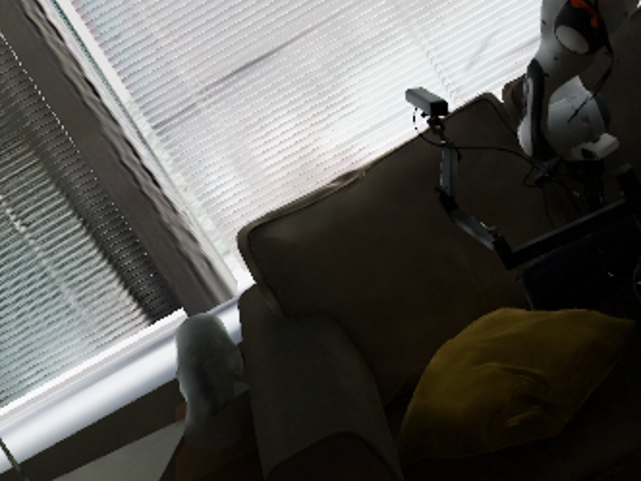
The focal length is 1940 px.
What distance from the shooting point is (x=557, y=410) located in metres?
3.814

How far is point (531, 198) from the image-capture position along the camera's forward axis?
4.223 meters

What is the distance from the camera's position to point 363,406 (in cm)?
385.1

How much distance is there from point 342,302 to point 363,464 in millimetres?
592

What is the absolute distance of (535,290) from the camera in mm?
4049

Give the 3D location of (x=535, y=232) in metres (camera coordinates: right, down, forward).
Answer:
(0.467, -0.017, 4.222)

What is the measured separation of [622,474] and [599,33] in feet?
2.837

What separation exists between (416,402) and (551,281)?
391 mm

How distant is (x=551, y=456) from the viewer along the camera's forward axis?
383.1 centimetres

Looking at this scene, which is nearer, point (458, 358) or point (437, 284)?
point (458, 358)

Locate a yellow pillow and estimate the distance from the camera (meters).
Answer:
[483, 387], 3.801 meters

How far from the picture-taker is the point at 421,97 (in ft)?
11.849

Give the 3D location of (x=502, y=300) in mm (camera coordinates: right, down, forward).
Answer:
(395, 129, 4208)

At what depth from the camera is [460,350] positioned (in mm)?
3926

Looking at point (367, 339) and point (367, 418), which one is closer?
point (367, 418)

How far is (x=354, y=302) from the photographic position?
4204 mm

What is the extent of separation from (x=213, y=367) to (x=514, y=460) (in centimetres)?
71.0
